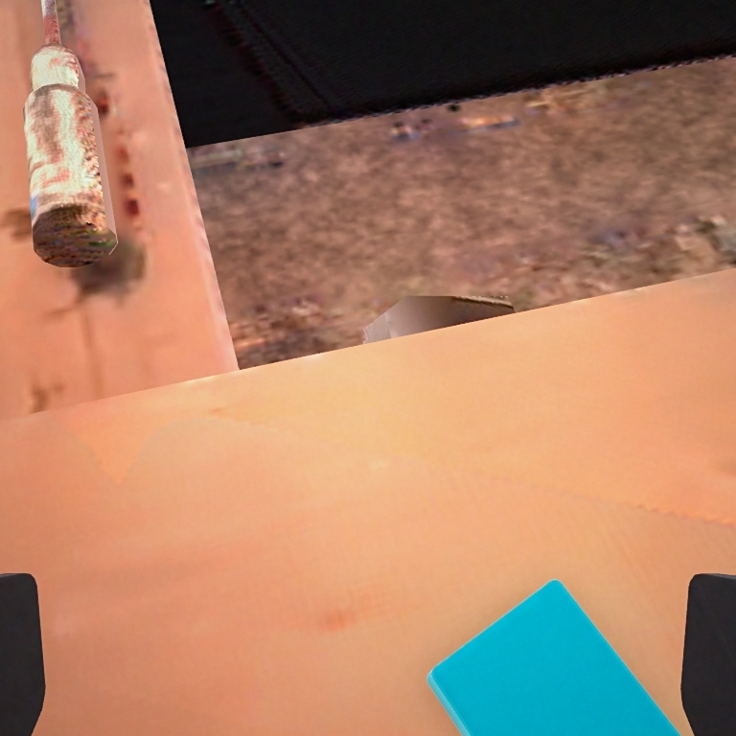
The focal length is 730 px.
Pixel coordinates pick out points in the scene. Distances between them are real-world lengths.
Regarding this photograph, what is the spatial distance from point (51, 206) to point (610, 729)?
0.764 ft

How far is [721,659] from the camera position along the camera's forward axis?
6.6 centimetres

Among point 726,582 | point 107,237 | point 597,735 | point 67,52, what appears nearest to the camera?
point 726,582

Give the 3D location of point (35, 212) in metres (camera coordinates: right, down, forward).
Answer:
(-0.117, -0.055, 0.256)

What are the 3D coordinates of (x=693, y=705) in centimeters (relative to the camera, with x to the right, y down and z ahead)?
(3.2, 3.3, 7.1)

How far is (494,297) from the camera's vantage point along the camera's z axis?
3.649 feet

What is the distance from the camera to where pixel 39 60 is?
0.294m

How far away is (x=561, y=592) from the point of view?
0.187m

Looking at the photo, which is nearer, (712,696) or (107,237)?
(712,696)

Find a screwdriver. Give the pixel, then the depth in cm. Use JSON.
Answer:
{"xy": [79, 156], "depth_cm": 26.6}

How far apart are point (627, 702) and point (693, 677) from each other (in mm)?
119

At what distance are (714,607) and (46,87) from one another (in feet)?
0.968

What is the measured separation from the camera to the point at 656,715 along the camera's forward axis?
17.4cm

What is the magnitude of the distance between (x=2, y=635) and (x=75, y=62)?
0.964 feet

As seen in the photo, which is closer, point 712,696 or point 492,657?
point 712,696

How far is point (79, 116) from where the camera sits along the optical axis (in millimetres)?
278

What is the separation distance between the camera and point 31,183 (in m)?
0.264

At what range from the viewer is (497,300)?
3.641 ft
